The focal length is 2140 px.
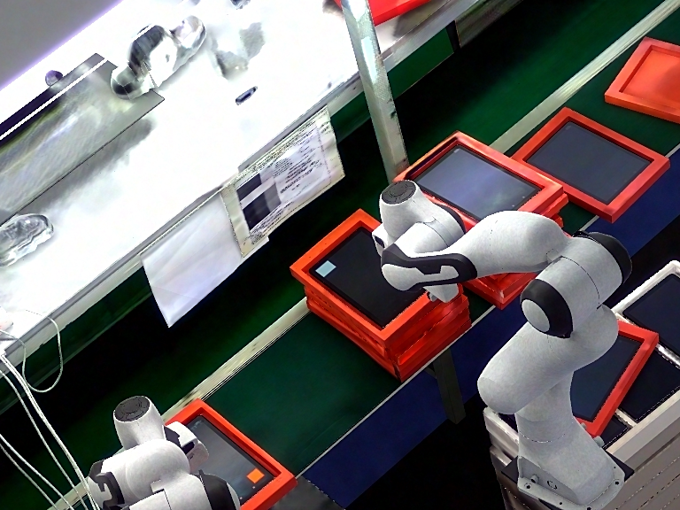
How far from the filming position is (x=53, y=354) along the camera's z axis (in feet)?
15.34

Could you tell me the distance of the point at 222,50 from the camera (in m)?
4.61

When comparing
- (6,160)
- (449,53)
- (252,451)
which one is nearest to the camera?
(252,451)

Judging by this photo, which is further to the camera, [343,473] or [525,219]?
[343,473]

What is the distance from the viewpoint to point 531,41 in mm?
5105

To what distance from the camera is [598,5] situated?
5142 mm

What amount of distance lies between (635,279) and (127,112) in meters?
1.59

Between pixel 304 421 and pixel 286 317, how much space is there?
29.3cm

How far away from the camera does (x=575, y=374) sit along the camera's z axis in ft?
15.30

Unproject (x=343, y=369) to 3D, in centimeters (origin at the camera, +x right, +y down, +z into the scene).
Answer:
(0.7, 24.4, 453.8)

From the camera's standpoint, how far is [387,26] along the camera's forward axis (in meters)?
4.54

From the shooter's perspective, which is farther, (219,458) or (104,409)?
(104,409)

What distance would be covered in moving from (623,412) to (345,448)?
3.096 ft

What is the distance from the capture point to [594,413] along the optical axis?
4.58 metres

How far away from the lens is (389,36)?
4.52m

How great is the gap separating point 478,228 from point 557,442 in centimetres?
53.8

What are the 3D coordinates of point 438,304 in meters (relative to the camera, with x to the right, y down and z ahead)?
(0.204, 0.102, 4.419)

